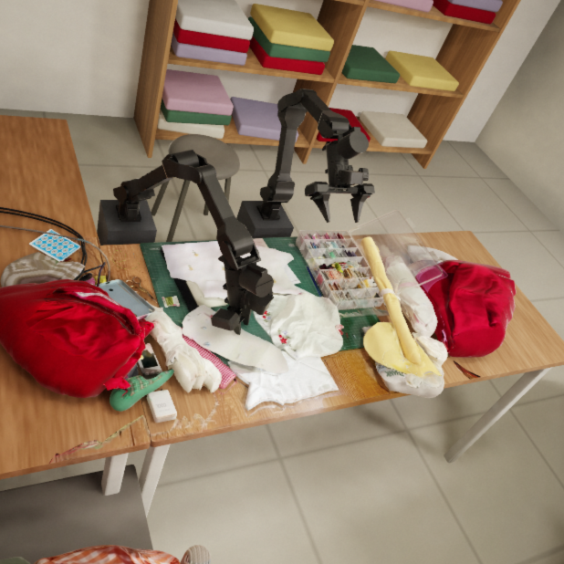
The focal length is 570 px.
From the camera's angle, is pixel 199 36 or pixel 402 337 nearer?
pixel 402 337

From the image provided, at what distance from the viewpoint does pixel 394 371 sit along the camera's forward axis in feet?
4.865

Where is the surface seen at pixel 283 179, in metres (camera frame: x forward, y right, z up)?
(1.762, 0.004, 0.320)

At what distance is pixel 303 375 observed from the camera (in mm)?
1438

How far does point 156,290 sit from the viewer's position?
149.0cm

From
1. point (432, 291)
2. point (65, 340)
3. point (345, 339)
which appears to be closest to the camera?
point (65, 340)

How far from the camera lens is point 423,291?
1726mm

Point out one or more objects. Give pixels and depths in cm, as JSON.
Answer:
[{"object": "green cutting mat", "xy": [161, 286], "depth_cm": 150.7}, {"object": "folded plain white cloth", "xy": [263, 389], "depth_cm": 135.8}]

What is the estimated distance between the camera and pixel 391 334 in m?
1.577

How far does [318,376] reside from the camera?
4.755ft

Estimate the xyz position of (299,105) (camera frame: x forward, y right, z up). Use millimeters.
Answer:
(1673, 53, 523)

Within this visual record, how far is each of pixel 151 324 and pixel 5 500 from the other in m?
0.515

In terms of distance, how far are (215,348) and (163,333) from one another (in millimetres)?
139

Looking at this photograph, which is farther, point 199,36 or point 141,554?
point 199,36

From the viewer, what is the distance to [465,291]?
5.401 ft

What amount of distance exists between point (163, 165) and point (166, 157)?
28 mm

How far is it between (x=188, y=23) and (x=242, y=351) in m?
1.975

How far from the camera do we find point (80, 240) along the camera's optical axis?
1512 mm
